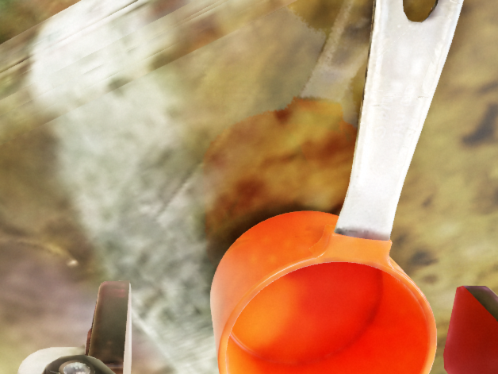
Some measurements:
Q: Gripper needs to face the orange scoop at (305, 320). What's the shift across and up/down?
A: That's 1.3cm to the right and 1.9cm down.
Q: Check the distance from my fingertips to the surface at (475, 233).
A: 6.7cm away.
Q: For a student exercise: find the displacement, in the gripper frame, from the fingertips to the surface at (77, 140).
A: Head 5.0cm to the left, 3.4cm up and 2.3cm forward.
Q: need to line the fingers up with the surface at (35, 150), which way, left or right?
A: Looks like left.
Q: What's the forward offset of the orange scoop from the fingertips along the tool axis?
A: 2.9cm along the approach axis.
